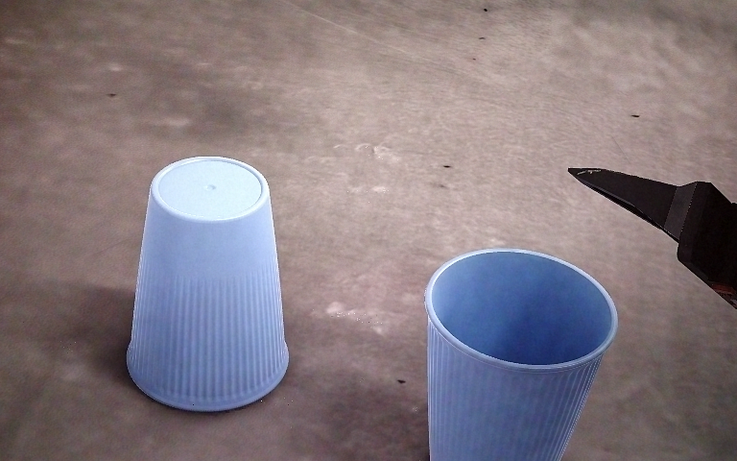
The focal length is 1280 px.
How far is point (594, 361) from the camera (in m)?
0.535
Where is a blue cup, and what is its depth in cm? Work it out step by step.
Pixel: (518, 390)
Edges: (427, 354), (603, 354)
Size in the image = 603 − 427 = 176 px
Actual size ≈ 7.5 cm
Distance = focal length × actual size ÷ size in the image = 1280 × 7.5 ÷ 176 = 54.5 cm
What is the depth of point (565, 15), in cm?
104.1
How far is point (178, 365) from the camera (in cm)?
62.1
